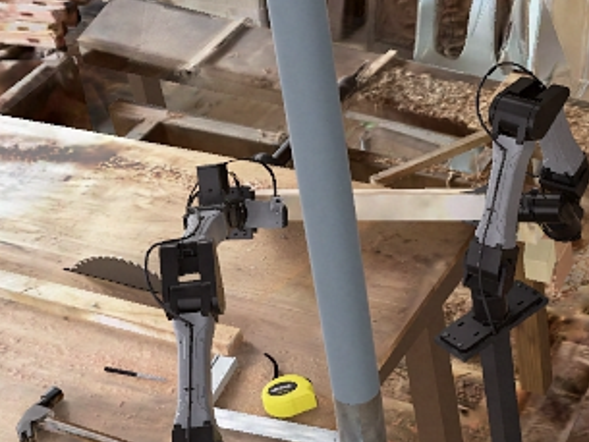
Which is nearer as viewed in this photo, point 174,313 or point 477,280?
point 174,313

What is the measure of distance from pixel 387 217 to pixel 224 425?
21.26 inches

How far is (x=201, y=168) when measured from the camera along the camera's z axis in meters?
2.659

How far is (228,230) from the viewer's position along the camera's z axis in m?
2.613

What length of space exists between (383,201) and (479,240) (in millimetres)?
311

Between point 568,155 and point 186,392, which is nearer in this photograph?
point 186,392

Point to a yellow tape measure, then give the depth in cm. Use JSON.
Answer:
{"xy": [279, 392], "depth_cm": 251.9}

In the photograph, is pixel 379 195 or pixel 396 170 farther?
pixel 396 170

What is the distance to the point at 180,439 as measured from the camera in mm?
2285

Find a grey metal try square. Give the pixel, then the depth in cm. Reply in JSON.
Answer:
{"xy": [236, 417], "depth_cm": 252.9}

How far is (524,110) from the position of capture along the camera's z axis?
245.3cm

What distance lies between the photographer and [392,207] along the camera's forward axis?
278.5 cm

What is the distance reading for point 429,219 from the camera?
2.765m

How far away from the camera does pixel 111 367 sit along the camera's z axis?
106.23 inches

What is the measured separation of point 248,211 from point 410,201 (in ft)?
1.010

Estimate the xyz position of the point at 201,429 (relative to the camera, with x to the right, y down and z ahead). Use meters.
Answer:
(-0.144, 0.325, 2.285)

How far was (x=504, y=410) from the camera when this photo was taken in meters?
2.707

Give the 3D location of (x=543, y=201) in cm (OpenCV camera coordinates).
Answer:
(45.7, -3.6, 265.7)

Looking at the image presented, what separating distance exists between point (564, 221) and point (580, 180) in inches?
3.18
